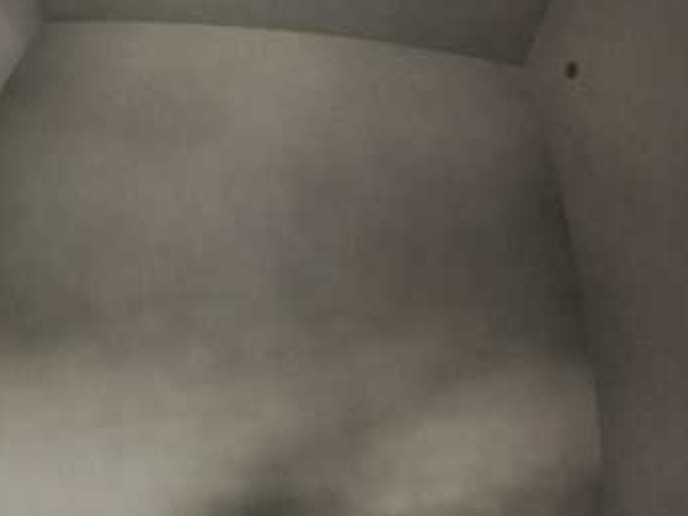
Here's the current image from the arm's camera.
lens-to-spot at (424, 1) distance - 22.1 cm.
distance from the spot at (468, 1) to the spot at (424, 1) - 2.0 cm.
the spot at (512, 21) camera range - 22.6 cm.
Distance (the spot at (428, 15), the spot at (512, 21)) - 3.9 cm.
